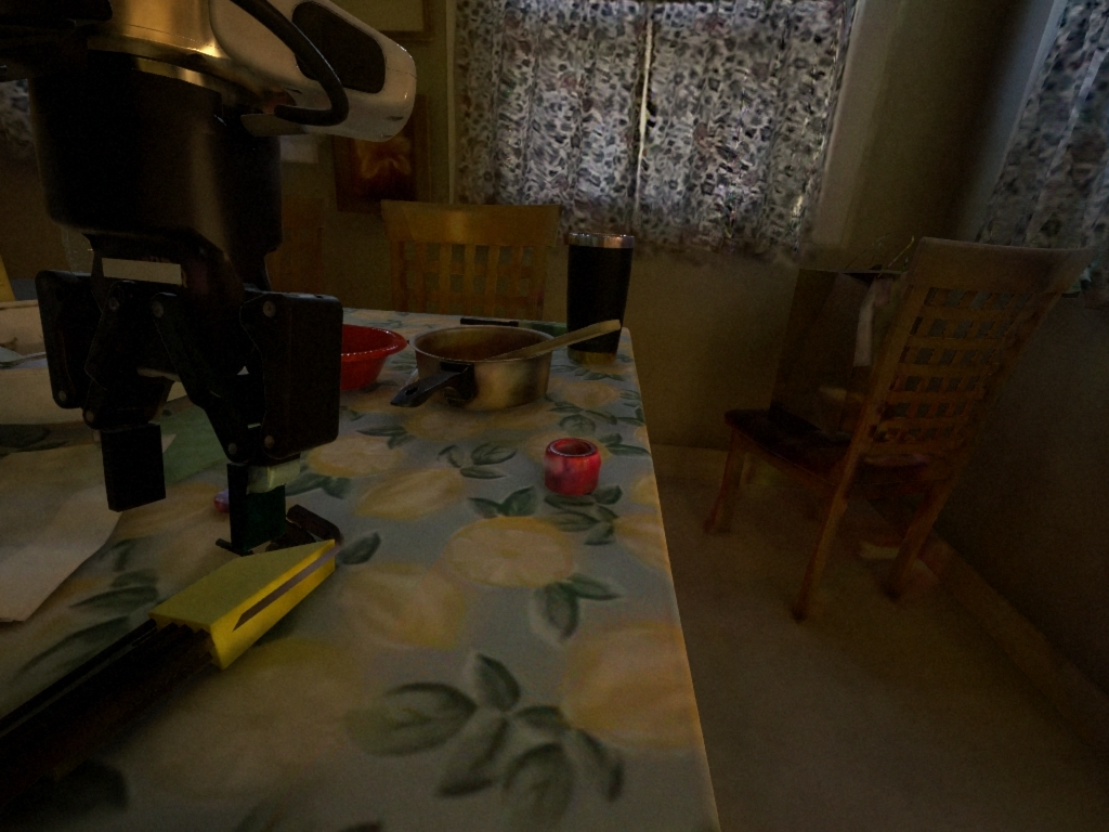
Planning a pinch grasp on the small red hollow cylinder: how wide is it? In reality, the small red hollow cylinder is 4.3 centimetres wide.
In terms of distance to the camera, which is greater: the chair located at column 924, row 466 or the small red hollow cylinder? In terms of distance to the camera, between the chair located at column 924, row 466 and the small red hollow cylinder the larger belongs to the chair.
